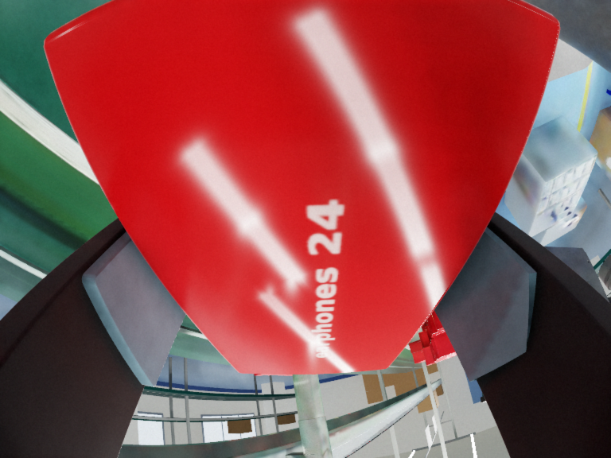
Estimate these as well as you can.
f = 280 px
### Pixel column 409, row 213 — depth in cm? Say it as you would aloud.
four centimetres

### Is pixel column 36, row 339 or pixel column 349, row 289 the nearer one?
pixel column 36, row 339

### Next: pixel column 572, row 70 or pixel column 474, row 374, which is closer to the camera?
pixel column 474, row 374

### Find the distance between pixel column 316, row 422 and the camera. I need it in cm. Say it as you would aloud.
forty centimetres

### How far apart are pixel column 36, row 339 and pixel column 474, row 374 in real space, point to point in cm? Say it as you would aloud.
seven centimetres

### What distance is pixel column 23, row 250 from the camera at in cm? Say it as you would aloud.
thirty-four centimetres

